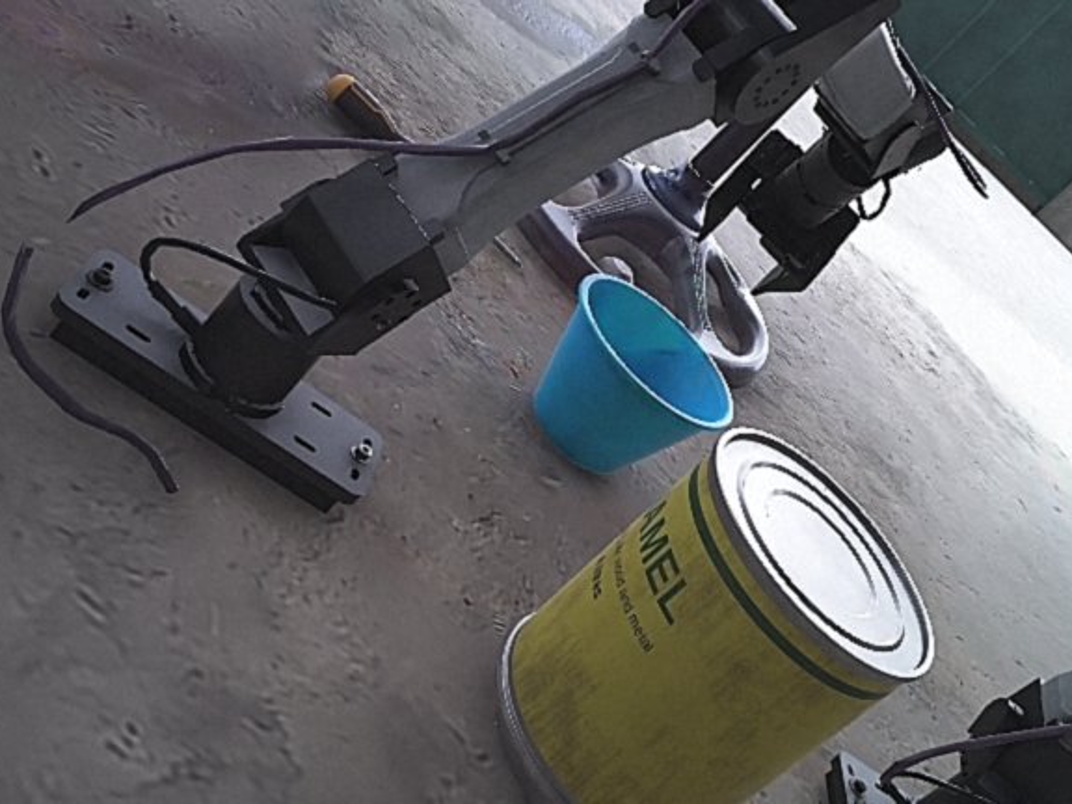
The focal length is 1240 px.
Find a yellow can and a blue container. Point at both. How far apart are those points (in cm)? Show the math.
Yellow can: at (665, 618), depth ≈ 64.3 cm
Blue container: at (618, 375), depth ≈ 93.3 cm
Gap across the image ≈ 14.0 cm
Depth gap = 93.3 - 64.3 = 29.0 cm
Total distance = √(gap across the image² + depth gap²) = √(14.0² + 29.0²) = 32.2 cm
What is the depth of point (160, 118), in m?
0.911
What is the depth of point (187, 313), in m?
0.714
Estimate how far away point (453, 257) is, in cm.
71.3
